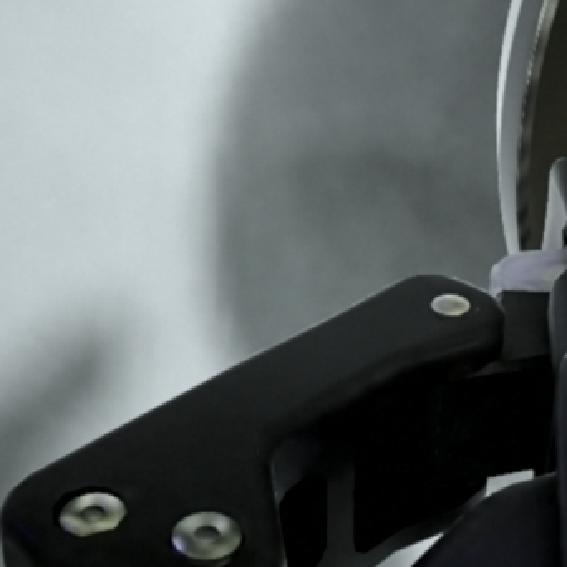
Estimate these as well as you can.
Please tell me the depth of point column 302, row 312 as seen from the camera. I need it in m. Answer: 0.290 m.
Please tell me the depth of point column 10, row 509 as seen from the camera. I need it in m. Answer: 0.092 m.
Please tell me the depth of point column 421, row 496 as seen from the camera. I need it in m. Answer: 0.128 m.
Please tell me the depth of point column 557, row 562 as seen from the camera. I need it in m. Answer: 0.089 m.
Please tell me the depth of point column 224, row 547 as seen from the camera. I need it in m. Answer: 0.087 m.
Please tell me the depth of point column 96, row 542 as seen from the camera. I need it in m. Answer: 0.089 m.
